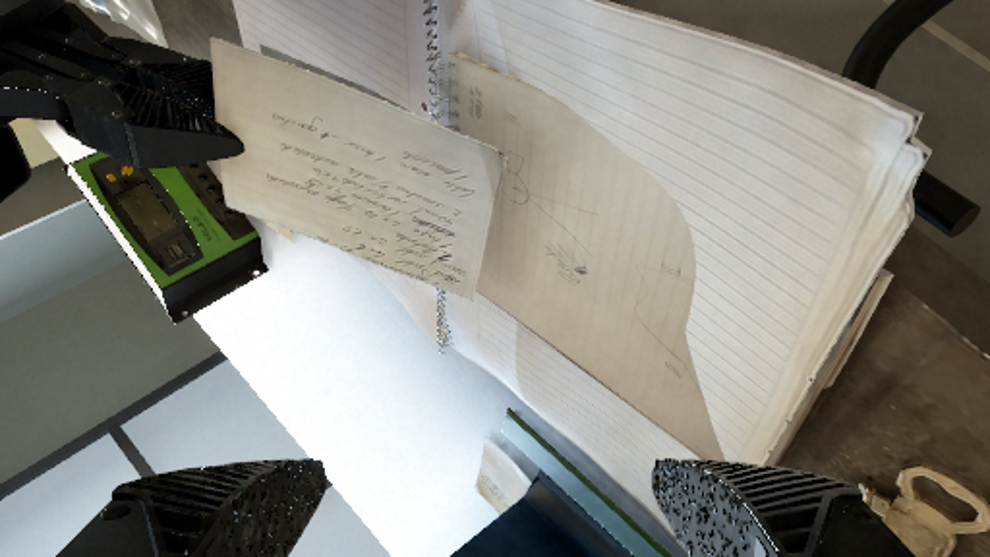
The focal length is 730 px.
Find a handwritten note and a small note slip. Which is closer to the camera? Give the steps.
Handwritten note: pixel (343, 147), depth ~ 35.1 cm
Small note slip: pixel (499, 470), depth ~ 59.2 cm
Depths: 35.1 < 59.2
Answer: handwritten note
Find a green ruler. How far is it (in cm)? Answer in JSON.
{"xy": [617, 519], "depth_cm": 48.9}
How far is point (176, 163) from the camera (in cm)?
36.3
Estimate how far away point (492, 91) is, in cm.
34.0
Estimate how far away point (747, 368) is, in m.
0.312
